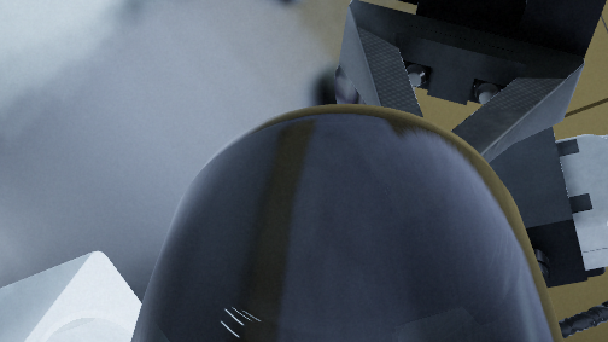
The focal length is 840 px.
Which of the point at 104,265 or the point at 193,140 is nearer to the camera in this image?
the point at 104,265

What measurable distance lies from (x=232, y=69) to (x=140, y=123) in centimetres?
11.2

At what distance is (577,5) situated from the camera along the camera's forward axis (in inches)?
8.89

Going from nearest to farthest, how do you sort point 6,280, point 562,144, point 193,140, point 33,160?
point 6,280 → point 33,160 → point 193,140 → point 562,144

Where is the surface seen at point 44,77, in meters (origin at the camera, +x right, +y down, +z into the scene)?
(-0.108, -0.039, 0.353)

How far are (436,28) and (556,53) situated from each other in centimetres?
3.4

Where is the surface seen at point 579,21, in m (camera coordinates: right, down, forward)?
(0.076, -0.041, 0.228)

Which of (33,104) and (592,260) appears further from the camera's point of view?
(592,260)

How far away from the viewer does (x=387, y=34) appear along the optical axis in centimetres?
22.7

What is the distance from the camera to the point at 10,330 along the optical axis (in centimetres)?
23.4

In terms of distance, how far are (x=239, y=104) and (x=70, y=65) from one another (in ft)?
0.456

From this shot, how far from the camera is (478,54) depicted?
0.741 feet

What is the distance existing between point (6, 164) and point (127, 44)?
116 millimetres

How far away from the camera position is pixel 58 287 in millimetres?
244

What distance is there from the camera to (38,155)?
1.097ft

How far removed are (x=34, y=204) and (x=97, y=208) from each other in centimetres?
3.5

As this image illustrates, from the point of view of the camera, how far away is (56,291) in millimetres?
242

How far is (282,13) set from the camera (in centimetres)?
59.7

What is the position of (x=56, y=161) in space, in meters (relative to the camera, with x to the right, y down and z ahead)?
(-0.100, -0.004, 0.342)

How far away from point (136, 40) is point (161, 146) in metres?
0.057

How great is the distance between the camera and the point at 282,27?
0.588 m

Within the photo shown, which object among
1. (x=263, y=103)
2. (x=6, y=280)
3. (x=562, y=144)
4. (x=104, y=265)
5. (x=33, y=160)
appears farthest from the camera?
(x=263, y=103)

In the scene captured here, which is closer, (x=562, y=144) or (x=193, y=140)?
(x=193, y=140)
